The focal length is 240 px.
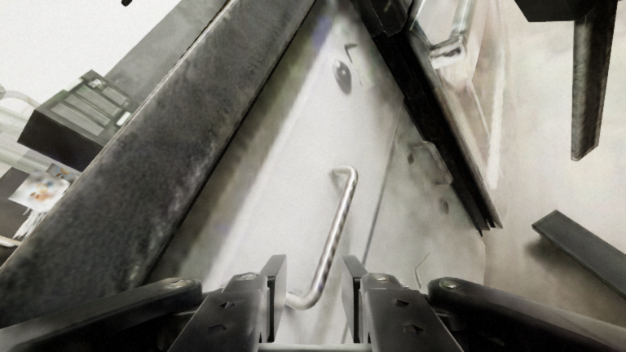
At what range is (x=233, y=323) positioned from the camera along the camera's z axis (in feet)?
0.13

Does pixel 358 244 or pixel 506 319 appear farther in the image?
pixel 358 244

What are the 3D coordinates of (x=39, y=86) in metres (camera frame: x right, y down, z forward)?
(-0.588, -0.192, 0.524)

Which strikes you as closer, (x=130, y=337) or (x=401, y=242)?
(x=130, y=337)

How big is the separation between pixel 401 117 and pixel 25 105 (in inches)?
29.29

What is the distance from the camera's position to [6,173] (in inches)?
18.57

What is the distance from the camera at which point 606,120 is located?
715 mm

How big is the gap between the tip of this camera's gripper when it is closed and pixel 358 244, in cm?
12.0

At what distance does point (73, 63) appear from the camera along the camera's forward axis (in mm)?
564

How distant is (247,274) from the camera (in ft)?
0.26

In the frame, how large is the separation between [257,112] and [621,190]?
3.081ft

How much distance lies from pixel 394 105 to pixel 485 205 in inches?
13.58

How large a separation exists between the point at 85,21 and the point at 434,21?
30.43 inches

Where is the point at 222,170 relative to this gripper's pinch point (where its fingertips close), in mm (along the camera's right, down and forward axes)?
(-53, -52, 22)

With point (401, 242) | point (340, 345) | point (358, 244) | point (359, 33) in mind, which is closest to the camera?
point (340, 345)

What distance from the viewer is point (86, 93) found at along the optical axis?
15.26 inches

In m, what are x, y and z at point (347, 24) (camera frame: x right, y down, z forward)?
(0.034, -0.148, 0.239)

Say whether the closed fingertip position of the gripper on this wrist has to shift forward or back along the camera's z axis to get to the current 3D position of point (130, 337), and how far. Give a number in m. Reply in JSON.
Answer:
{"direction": "back", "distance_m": 0.058}

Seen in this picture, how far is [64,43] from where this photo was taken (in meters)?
0.56

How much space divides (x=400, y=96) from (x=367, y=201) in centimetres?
15.7

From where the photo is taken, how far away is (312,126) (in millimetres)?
196

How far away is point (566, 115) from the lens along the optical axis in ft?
2.58

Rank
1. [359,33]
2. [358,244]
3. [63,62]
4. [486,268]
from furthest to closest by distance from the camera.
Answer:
[486,268]
[63,62]
[359,33]
[358,244]

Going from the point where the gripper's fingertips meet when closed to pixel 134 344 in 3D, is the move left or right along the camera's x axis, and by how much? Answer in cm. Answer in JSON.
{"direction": "left", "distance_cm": 4.6}

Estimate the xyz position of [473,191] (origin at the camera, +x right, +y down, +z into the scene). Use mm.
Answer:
(304, 29, 461)

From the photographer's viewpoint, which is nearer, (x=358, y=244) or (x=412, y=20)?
(x=358, y=244)

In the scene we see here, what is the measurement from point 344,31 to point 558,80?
1.07 m
